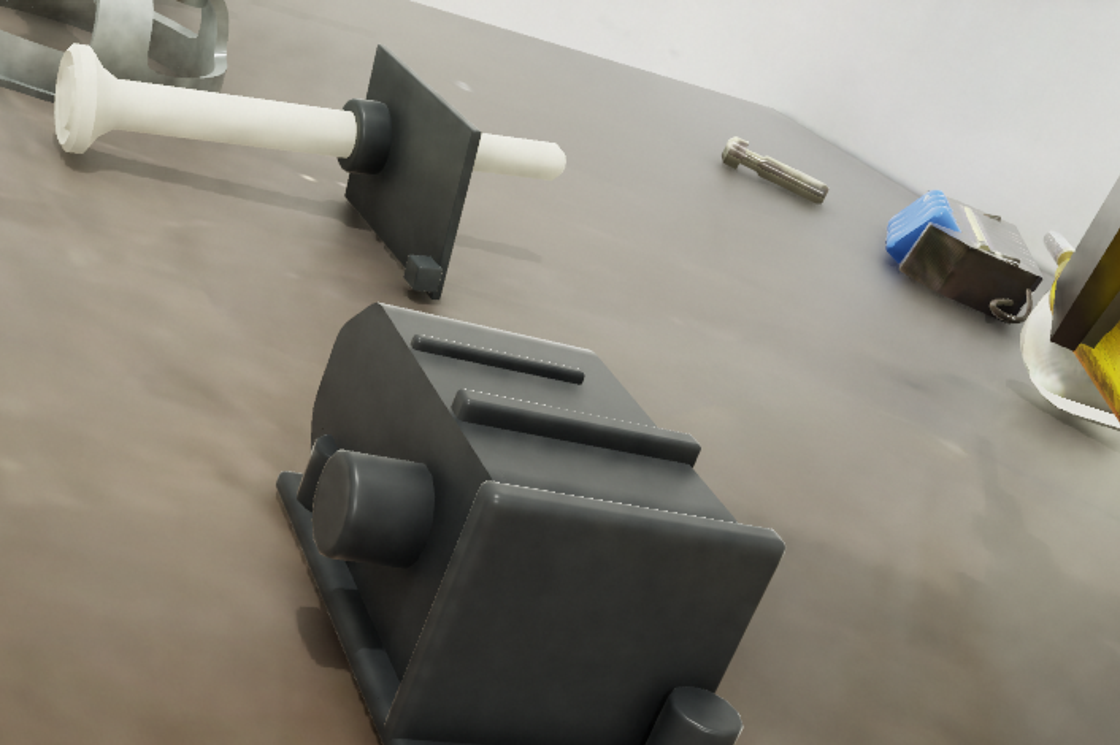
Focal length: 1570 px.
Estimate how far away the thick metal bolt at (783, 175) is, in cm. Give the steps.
Actual span ≈ 3.9 cm
Opposite edges: (725, 147), (824, 196)
Apparent span = sqrt((824 - 725)^2 + (196 - 147)^2) = 110 px
Depth = focal length * actual span / apparent span = 1570 * 3.9 / 110 = 55.7 cm
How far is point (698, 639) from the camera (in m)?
0.17
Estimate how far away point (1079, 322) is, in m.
0.23
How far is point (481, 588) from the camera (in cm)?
15.5
